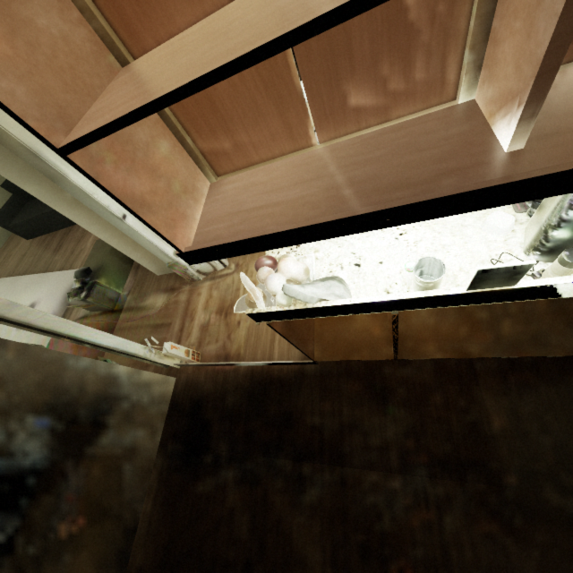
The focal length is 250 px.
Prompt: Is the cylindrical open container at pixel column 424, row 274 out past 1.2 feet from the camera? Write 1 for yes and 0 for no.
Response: 1

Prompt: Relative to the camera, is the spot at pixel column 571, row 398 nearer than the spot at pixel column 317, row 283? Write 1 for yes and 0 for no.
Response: 0

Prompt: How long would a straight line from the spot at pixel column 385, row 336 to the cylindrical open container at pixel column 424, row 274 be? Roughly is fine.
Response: 3 feet

